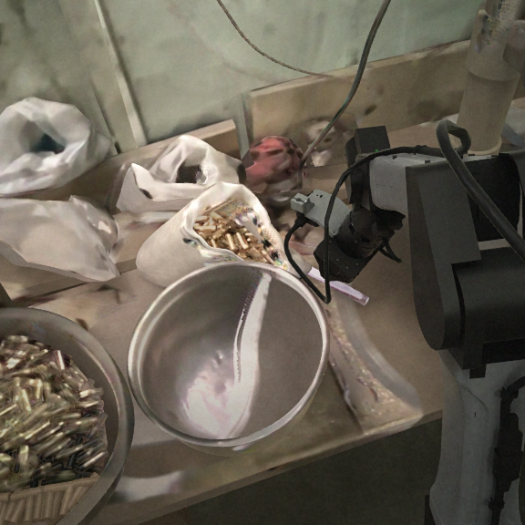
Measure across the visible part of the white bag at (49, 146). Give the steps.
Real size ~ 13.9 cm
Endpoints: (44, 188), (56, 102)
Apparent size = sqrt((56 - 44)**2 + (188 - 102)**2) = 87 px
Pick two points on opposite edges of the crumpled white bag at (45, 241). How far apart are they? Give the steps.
Real size ~ 10.3 cm
Endpoints: (44, 200), (47, 270)
Apparent size = sqrt((47 - 44)**2 + (270 - 200)**2) = 70 px
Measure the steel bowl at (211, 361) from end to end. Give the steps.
Real size ~ 24.6 cm
Endpoints: (187, 445), (267, 263)
Apparent size = sqrt((267 - 187)**2 + (445 - 263)**2) = 199 px
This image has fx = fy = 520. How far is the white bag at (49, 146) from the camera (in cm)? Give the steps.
Distance = focal length * real size / apparent size = 520 * 13.9 / 87 = 83.1 cm
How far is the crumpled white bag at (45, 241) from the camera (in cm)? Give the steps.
Distance = focal length * real size / apparent size = 520 * 10.3 / 70 = 76.5 cm
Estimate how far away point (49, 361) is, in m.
0.63
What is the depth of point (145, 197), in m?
0.84
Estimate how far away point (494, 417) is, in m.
0.36
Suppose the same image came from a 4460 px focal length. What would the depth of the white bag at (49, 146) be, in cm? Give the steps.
Distance = focal length * real size / apparent size = 4460 * 13.9 / 87 = 712.6 cm
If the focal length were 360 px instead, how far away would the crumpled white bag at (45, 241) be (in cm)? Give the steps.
Distance = focal length * real size / apparent size = 360 * 10.3 / 70 = 53.0 cm
